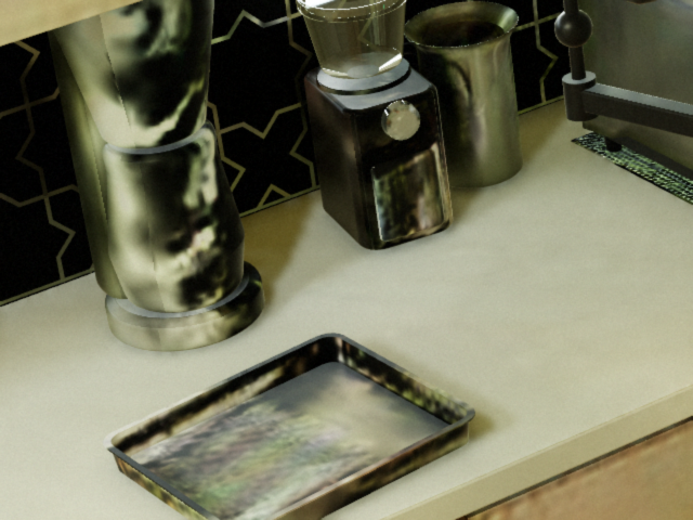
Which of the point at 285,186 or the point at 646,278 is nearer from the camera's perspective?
the point at 646,278

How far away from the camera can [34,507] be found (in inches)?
95.38

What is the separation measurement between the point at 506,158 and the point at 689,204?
22.4 centimetres

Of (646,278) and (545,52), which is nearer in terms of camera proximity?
(646,278)

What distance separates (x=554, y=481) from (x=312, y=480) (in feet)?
0.75

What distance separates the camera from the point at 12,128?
2.73 m

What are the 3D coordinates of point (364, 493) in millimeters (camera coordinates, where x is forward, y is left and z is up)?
(2363, -16, -215)

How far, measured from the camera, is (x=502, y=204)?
2864 mm

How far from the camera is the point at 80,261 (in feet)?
9.29

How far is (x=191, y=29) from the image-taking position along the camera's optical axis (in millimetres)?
2524

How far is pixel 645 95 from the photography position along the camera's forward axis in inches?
82.41

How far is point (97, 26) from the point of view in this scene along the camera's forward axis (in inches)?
98.23

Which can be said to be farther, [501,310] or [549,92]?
[549,92]

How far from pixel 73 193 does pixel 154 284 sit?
8.52 inches

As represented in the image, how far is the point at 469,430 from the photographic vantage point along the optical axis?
244.4 centimetres

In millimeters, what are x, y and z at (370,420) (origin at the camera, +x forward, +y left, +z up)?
(2480, -24, -155)

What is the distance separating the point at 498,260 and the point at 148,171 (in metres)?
0.41
